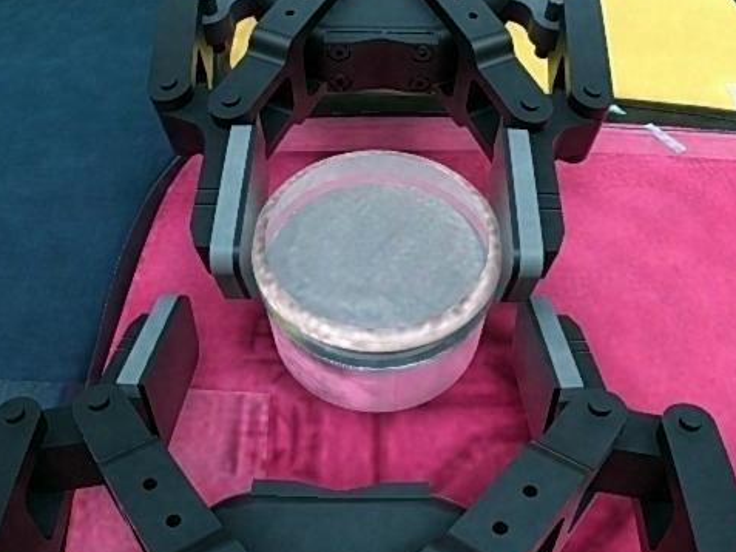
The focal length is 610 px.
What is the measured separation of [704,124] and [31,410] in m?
0.261

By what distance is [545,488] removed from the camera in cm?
9.2

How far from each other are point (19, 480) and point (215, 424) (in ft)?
0.202

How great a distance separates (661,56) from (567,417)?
8.60 inches

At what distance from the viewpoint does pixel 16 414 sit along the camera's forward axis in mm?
109

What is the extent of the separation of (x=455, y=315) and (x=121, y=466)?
0.239 ft

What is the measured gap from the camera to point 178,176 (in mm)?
208

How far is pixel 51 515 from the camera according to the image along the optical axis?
11.2 cm

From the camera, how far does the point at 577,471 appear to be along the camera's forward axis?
0.310 ft

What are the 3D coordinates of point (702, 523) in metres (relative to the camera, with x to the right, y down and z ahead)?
(0.056, 0.043, 0.087)

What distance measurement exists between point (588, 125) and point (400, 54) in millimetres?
55

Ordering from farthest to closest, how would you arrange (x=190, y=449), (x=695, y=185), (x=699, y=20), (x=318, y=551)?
1. (x=699, y=20)
2. (x=695, y=185)
3. (x=190, y=449)
4. (x=318, y=551)

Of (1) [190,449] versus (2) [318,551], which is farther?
(1) [190,449]

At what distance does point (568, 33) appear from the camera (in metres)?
0.155

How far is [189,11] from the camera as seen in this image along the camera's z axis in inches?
6.28

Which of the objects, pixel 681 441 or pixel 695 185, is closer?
pixel 681 441

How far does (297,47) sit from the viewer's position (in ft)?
0.495

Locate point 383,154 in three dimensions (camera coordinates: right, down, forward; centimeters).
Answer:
(0.4, -3.1, 15.6)

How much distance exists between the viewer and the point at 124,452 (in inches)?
3.89

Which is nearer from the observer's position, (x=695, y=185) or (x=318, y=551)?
(x=318, y=551)

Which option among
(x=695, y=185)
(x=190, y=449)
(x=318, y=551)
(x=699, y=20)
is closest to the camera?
(x=318, y=551)

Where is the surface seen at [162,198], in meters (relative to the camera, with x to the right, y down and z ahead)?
(-0.071, -0.026, 0.202)
